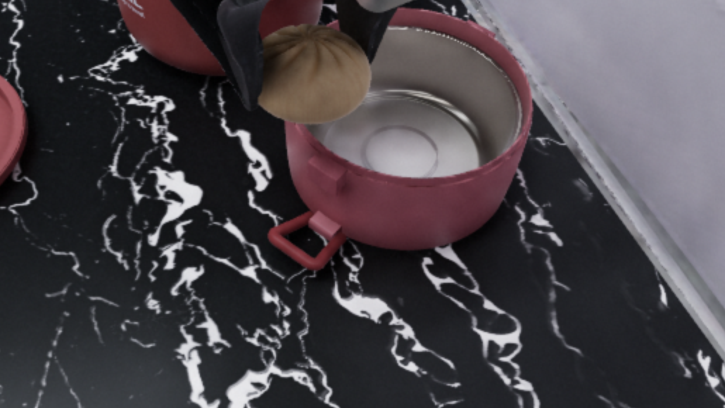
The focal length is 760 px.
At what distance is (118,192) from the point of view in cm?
46.3

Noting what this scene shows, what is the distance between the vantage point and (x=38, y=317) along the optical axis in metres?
0.41

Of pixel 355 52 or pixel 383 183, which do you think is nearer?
pixel 355 52

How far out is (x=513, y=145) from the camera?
0.42m

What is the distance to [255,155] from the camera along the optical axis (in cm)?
48.7

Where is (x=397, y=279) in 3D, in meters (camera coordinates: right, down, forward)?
(0.020, 0.043, 0.437)

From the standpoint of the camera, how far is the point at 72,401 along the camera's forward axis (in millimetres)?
381

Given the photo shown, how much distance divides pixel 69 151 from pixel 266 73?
195mm

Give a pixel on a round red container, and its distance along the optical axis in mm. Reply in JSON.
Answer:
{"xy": [427, 93], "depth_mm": 520}

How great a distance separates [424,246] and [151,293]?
6.21 inches

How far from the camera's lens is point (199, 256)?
438 mm

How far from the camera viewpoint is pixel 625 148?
55.9cm

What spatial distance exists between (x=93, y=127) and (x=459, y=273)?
25.4 cm

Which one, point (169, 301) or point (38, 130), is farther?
point (38, 130)

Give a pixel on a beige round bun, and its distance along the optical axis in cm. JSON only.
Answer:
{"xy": [328, 85], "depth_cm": 34.5}

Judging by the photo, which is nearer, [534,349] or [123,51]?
[534,349]

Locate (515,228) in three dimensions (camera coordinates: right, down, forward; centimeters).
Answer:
(9.4, 1.5, 46.4)

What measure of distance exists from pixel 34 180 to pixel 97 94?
79mm

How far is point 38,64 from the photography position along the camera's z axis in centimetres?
52.6
